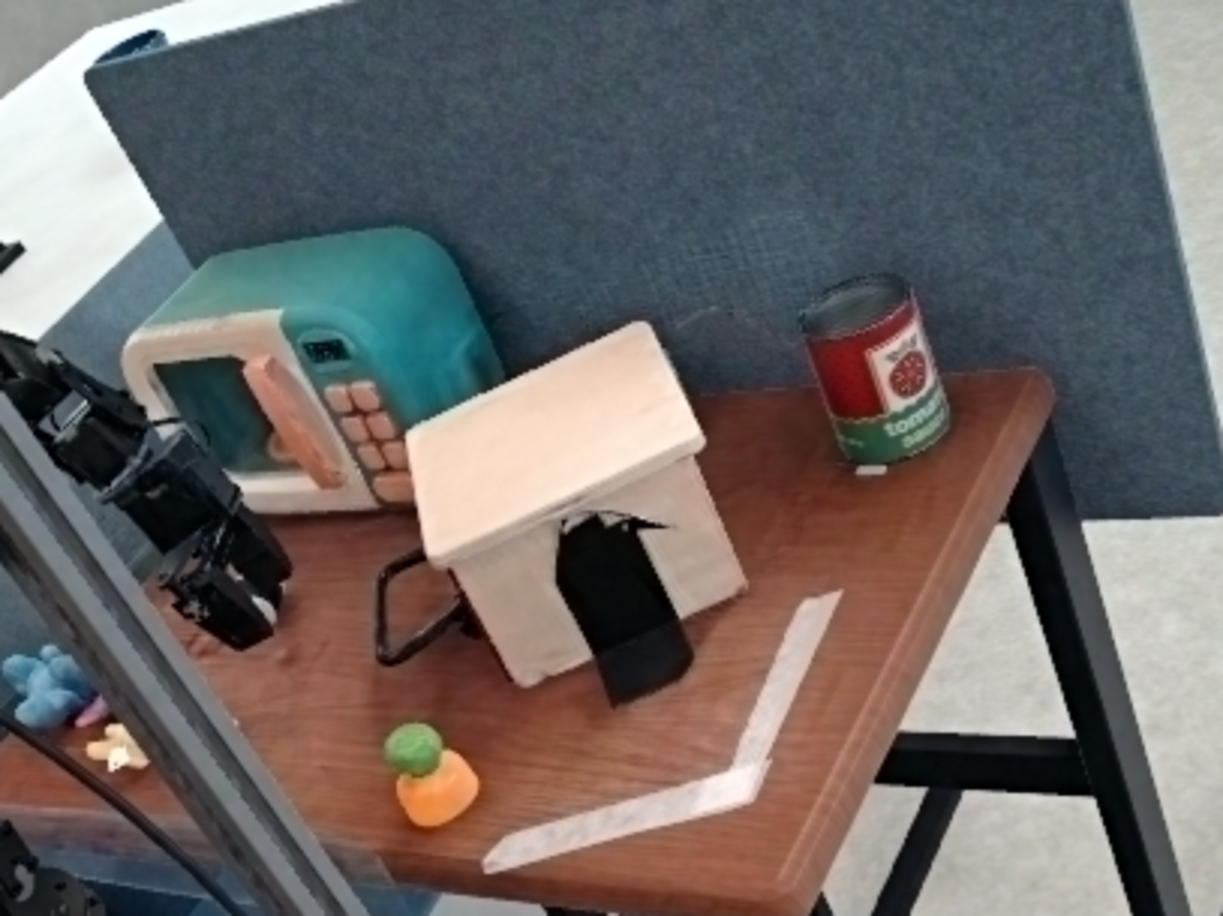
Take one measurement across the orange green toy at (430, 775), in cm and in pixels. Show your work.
Real size ≈ 5.2 cm
Edges: (405, 724), (453, 819)
Size in the image = √((453 - 405)² + (819 - 724)²) = 106 px
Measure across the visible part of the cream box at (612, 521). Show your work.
Real size ≈ 13.1 cm
Edges: (466, 591), (702, 480)
Size in the image = √((702 - 466)² + (591 - 480)²) = 261 px
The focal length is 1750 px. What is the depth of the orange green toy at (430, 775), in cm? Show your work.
Depth = focal length × real size / size in the image = 1750 × 5.2 / 106 = 85.8 cm
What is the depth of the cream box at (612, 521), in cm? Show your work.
Depth = focal length × real size / size in the image = 1750 × 13.1 / 261 = 87.8 cm
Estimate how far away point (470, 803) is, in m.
0.862
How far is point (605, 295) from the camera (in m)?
1.067
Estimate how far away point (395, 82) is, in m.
1.023
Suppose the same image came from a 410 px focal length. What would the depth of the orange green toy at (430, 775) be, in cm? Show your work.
Depth = focal length × real size / size in the image = 410 × 5.2 / 106 = 20.1 cm
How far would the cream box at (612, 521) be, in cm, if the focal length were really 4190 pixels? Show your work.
Depth = focal length × real size / size in the image = 4190 × 13.1 / 261 = 210.3 cm
